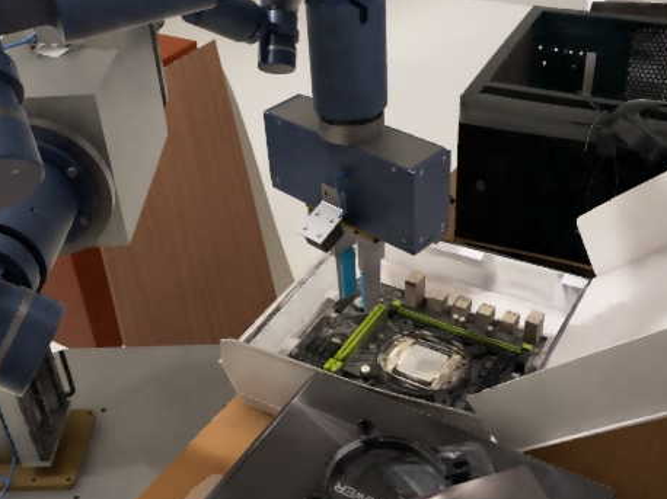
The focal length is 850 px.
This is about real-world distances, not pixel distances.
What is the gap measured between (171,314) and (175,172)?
353 millimetres

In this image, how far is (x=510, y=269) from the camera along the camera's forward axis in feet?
2.885

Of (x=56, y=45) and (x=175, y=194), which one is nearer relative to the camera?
(x=56, y=45)

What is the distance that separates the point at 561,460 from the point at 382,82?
0.368 metres

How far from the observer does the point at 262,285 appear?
7.335ft

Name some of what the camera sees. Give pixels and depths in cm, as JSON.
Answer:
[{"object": "black ring bracket", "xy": [450, 469], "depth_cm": 58.3}, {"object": "black pc case", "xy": [568, 141], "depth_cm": 85.6}]

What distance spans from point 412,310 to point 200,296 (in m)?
1.267

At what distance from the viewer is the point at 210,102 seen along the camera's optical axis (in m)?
2.188

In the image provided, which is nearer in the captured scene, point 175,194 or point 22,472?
point 22,472

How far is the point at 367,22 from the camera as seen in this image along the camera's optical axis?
1.914 feet

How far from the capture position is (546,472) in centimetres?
59.8

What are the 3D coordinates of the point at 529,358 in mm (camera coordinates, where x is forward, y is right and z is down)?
(798, 181, 101)

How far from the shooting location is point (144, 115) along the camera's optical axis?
1123 mm

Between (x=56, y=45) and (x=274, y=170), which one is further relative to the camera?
(x=56, y=45)

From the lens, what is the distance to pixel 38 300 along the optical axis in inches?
30.06

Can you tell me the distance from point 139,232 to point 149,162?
0.862 meters

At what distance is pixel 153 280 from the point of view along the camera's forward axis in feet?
6.507

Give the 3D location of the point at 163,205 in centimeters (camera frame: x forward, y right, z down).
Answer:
(203.4, -41.1, -10.6)
